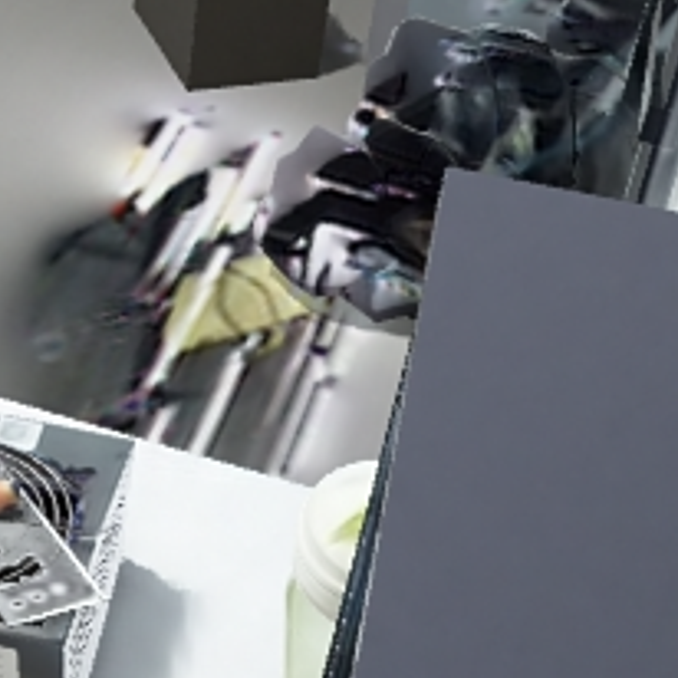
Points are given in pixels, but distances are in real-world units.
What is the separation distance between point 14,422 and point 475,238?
17.72 inches

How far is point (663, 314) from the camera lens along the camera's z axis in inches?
21.64

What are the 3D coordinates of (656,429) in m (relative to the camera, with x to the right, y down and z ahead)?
(0.090, 0.026, 0.505)

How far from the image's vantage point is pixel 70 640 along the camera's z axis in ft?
2.794

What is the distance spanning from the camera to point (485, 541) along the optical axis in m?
0.458

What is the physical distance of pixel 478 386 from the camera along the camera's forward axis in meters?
0.508

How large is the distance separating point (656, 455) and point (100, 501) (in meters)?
0.475

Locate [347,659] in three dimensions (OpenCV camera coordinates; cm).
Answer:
(0.3, 14.0, 75.6)

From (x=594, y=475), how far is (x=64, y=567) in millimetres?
448

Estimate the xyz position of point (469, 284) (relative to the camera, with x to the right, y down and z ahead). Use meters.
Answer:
(0.041, -0.017, 0.547)

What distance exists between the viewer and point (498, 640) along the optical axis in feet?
1.416

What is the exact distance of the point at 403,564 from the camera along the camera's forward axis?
0.447 m

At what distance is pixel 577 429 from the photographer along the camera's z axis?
49.9cm

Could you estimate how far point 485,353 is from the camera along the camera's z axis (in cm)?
52.0

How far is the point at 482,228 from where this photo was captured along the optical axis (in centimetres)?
57.3
